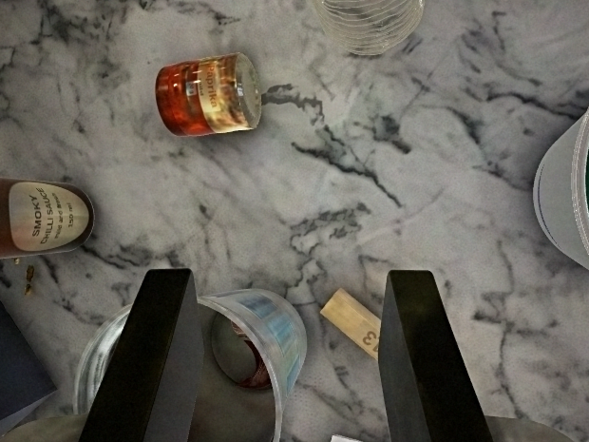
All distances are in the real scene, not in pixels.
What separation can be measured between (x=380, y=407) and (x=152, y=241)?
184 millimetres

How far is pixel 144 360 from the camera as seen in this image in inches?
2.58

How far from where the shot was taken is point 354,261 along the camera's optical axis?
0.320 m

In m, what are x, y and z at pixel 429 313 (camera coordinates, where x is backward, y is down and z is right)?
(-0.072, 0.013, 0.019)

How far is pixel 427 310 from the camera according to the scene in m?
0.073

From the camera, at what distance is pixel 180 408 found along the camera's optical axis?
75mm

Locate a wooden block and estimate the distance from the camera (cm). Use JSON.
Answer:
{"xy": [365, 322], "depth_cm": 29.3}

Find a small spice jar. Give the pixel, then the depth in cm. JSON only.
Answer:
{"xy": [209, 91], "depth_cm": 29.2}

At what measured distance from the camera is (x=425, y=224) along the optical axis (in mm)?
310

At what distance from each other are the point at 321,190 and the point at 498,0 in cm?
15.1

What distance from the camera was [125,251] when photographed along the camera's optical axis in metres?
0.355

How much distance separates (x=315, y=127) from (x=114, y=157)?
14.3 centimetres

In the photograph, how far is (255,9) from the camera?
332mm

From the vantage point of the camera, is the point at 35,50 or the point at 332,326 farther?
the point at 35,50

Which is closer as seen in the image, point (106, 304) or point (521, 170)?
point (521, 170)

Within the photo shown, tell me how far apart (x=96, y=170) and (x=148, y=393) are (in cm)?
32.7

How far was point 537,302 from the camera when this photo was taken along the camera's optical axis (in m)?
0.296

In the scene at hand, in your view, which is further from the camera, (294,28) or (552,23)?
(294,28)

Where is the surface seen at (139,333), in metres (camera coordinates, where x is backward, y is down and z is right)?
(-0.070, 0.015, -0.021)
